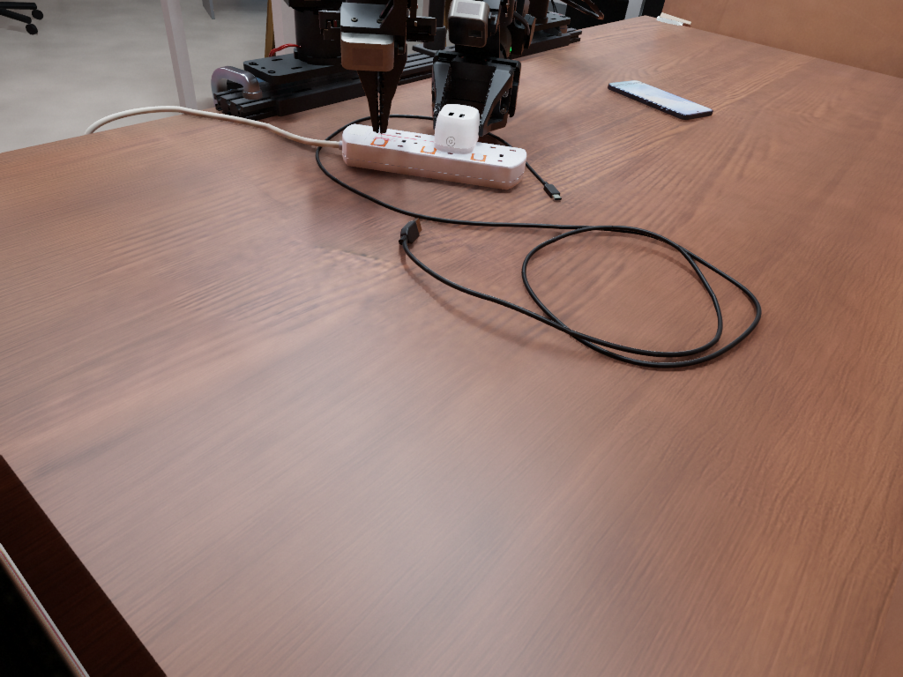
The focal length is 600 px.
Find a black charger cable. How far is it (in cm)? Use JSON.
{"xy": [586, 342], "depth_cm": 44.9}
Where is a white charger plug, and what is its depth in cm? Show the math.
Pixel: (461, 122)
Endpoints: (435, 125), (477, 132)
Apparent size = sqrt((477 - 435)^2 + (132 - 125)^2) = 43 px
Real size: about 4.5 cm
Distance = focal length * real size / apparent size = 600 * 4.5 / 43 = 62.8 cm
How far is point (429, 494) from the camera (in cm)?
33.4
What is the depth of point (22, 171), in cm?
58.1
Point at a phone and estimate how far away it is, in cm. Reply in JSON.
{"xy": [695, 111], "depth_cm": 90.2}
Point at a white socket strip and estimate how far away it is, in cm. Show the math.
Pixel: (410, 153)
Endpoints: (338, 142), (524, 170)
Apparent size = sqrt((524 - 338)^2 + (170 - 142)^2) = 188 px
Real size: about 20.1 cm
Distance = focal length * real size / apparent size = 600 * 20.1 / 188 = 64.1 cm
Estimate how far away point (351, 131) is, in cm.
66.4
